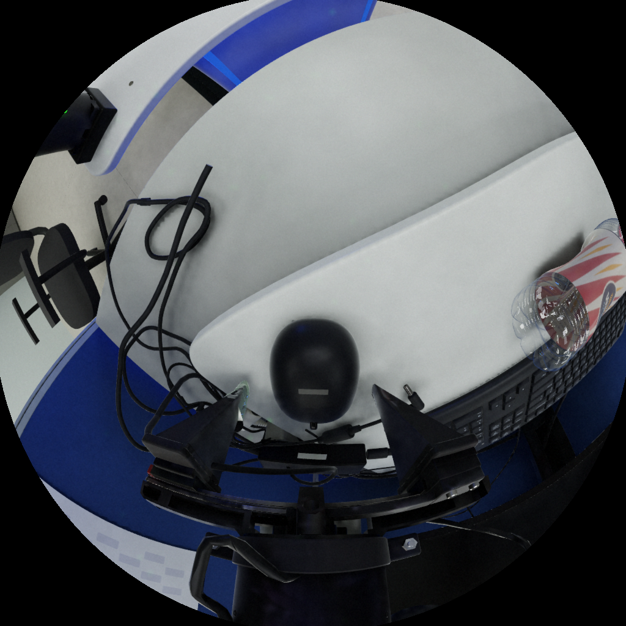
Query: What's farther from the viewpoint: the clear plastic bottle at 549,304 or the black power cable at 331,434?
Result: the black power cable
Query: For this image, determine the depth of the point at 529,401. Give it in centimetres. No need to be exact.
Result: approx. 16 centimetres
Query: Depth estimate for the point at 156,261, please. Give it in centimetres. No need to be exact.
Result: approx. 17 centimetres
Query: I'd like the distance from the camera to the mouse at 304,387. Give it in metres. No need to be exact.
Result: approx. 0.12 metres
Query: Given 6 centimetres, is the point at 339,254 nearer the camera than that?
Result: no
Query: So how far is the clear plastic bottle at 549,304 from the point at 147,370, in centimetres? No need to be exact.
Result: approx. 45 centimetres
